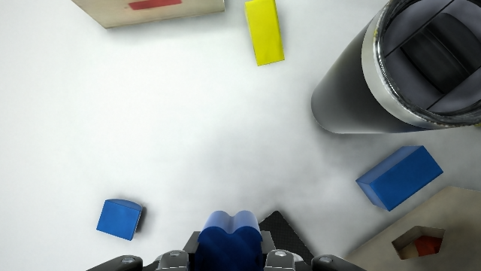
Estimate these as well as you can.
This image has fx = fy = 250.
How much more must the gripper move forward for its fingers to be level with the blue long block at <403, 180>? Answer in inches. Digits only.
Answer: 2.5
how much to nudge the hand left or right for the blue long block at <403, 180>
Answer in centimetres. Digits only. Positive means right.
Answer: 15.0
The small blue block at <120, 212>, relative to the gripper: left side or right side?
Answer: left
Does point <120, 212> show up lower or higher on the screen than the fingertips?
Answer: higher
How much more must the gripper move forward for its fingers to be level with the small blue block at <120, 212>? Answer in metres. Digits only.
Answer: 0.082
